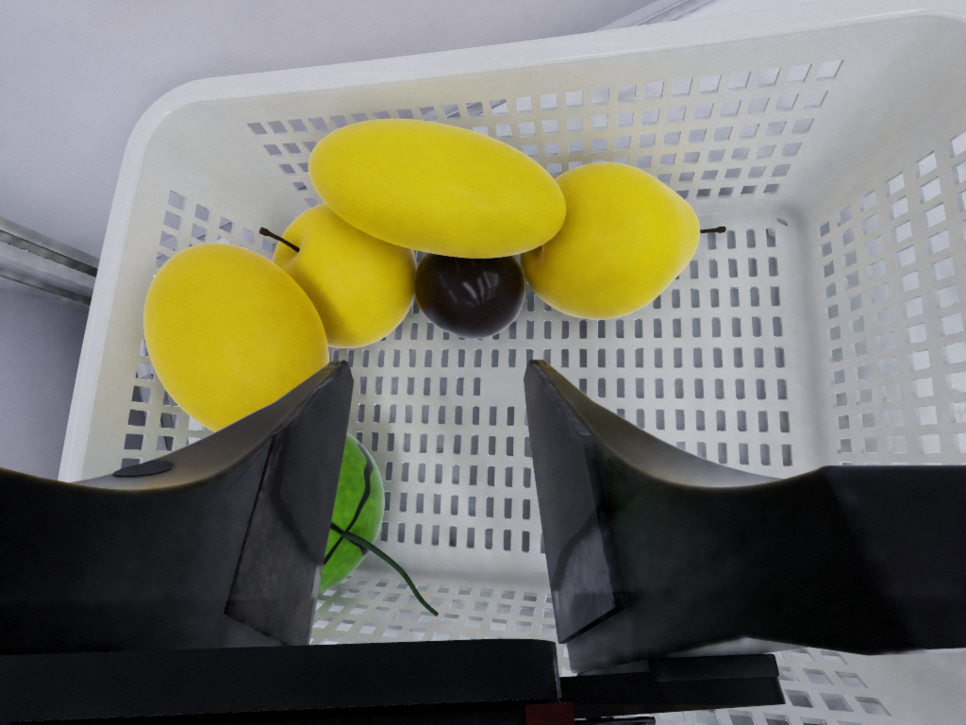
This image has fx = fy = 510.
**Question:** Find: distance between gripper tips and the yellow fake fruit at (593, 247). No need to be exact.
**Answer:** The fingertips are 0.10 m from the yellow fake fruit at (593, 247).

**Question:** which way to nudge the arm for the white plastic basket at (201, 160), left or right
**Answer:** Left, no doubt.

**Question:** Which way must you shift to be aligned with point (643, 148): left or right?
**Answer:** Right.

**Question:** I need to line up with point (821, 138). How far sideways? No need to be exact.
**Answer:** 0.16 m right, approximately.

